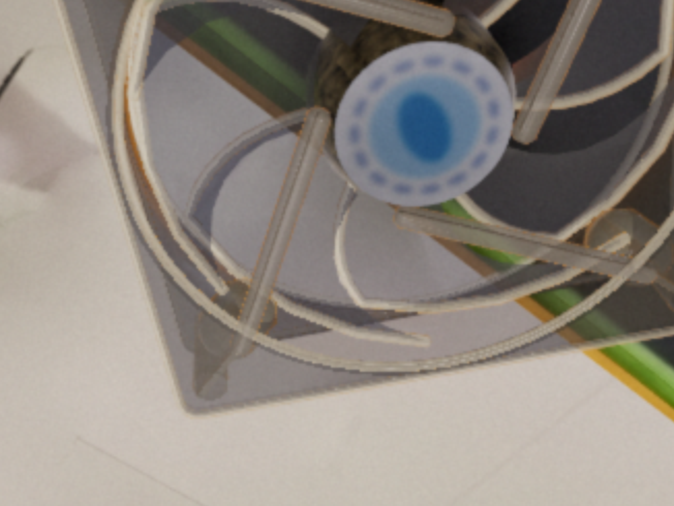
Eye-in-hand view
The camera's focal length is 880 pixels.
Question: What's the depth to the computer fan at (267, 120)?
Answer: 17.1 centimetres

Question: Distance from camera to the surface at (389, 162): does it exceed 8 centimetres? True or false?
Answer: true

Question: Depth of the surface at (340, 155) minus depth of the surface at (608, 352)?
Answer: -6.7 centimetres

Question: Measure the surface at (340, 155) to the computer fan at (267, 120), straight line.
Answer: 1.6 centimetres

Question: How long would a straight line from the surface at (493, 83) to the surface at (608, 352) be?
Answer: 9.9 centimetres

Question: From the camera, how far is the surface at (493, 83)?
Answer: 16.5 centimetres

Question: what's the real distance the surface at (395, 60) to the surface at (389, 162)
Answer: 2.0 centimetres

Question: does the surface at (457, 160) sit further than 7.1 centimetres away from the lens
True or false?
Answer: true

